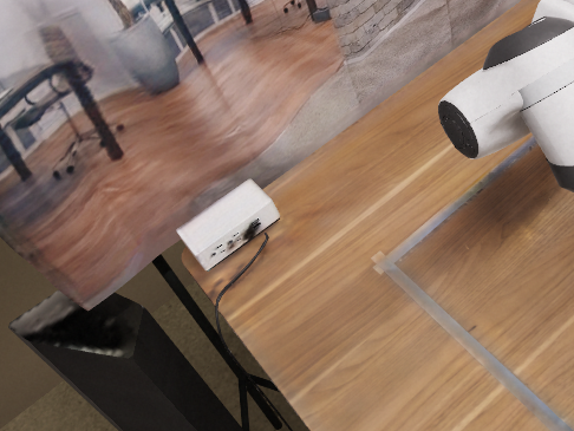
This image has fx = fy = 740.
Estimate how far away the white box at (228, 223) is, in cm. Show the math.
True size ≈ 14.1 cm
Edge pixels: (190, 251), (268, 196)
Size in pixels = √((268 − 190)² + (251 − 196)²) = 95 px
Distance from the camera = focal length × true size ÷ size in pixels = 740 × 14.1 ÷ 95 = 109.8 cm
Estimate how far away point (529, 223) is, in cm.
106.2
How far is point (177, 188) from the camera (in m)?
1.185
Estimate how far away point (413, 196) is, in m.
1.145
